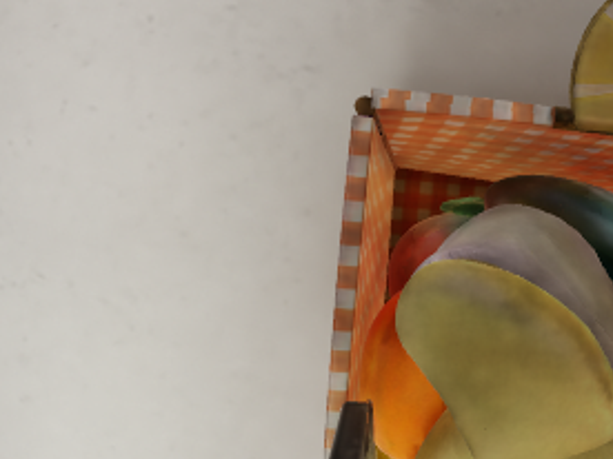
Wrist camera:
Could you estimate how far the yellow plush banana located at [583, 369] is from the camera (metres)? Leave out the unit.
0.130

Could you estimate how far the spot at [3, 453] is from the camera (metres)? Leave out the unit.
0.277

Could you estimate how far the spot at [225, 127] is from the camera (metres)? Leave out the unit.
0.258

